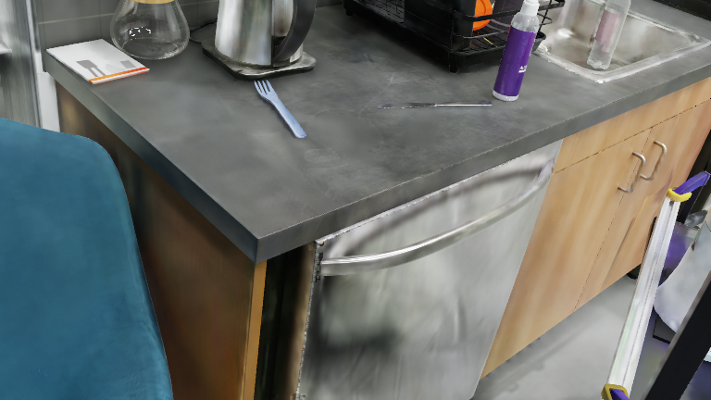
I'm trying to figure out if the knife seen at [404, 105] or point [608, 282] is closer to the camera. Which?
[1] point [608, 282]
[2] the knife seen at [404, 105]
2
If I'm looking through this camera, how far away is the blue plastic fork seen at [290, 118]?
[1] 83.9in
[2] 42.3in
2
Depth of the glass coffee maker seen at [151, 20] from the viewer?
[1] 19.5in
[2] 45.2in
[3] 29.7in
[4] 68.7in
2
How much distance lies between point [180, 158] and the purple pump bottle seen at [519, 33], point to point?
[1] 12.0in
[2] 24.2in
2
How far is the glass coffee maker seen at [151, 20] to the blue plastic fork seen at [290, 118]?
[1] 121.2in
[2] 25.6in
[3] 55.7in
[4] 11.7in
4
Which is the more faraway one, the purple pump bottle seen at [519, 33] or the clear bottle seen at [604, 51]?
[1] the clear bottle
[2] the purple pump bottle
1
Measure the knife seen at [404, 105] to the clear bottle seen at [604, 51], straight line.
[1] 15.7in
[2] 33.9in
2
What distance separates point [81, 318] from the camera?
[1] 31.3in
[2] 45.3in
2
